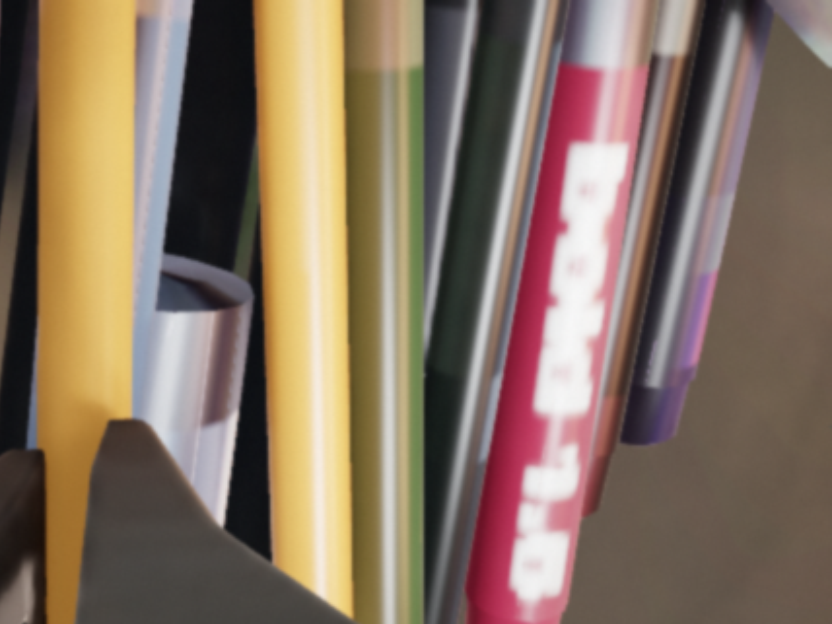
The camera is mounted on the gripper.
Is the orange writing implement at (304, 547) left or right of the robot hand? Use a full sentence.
The orange writing implement at (304, 547) is positioned to the gripper's right.
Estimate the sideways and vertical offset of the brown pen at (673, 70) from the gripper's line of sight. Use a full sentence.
For a straight-on approach to the brown pen at (673, 70), shift the end effector 0.052 m to the right and 0.025 m up.
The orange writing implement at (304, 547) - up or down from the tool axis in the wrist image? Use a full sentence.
For the fingers to point right at the orange writing implement at (304, 547), the wrist-cam view says move down.
